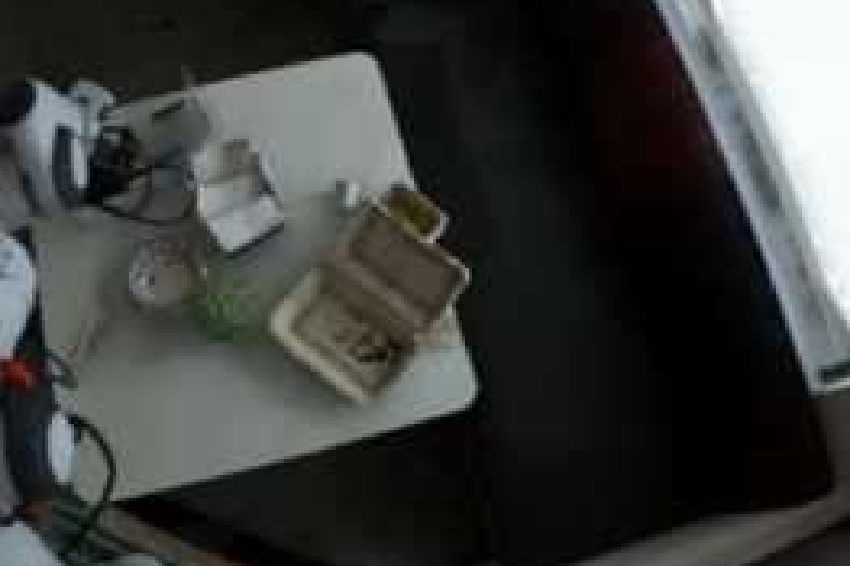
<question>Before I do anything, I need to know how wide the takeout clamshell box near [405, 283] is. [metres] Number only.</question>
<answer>0.22</answer>
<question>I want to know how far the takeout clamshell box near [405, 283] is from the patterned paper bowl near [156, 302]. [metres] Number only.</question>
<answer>0.46</answer>
